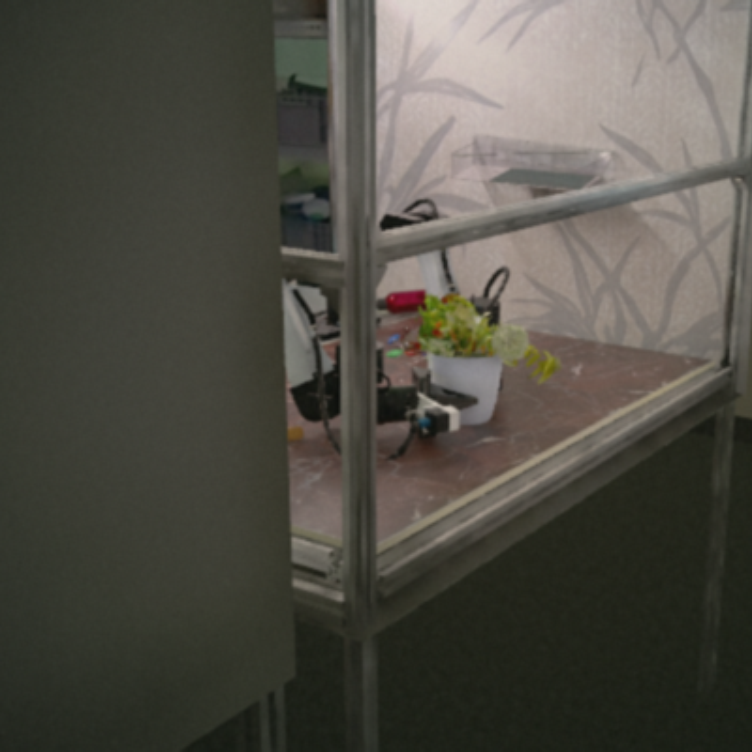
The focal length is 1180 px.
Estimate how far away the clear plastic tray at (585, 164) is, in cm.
259.0
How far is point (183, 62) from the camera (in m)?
1.027
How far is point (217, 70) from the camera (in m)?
1.061
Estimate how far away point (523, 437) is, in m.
1.878
